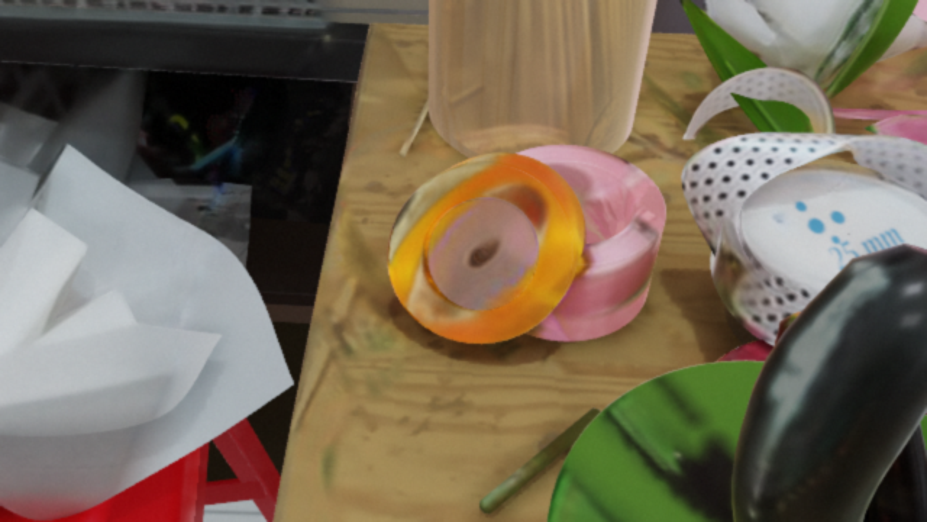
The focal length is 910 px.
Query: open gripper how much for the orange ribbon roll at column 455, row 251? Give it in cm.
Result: Roughly 7.2 centimeters
